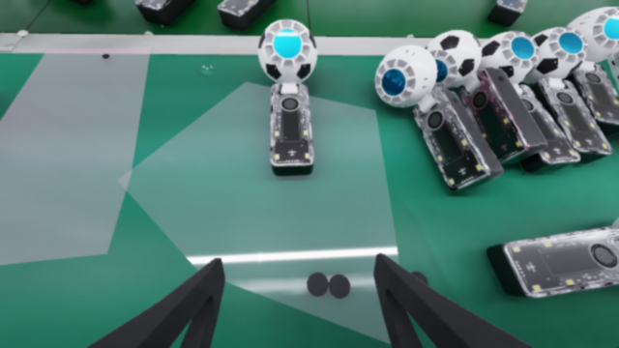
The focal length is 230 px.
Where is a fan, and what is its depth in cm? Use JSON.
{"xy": [401, 79], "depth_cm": 24.1}
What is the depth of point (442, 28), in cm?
37.2
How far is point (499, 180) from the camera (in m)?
0.245
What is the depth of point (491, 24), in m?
0.383
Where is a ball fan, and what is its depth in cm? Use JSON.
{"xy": [534, 259], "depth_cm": 18.1}
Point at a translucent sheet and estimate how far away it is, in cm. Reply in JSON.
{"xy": [61, 154], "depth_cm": 23.3}
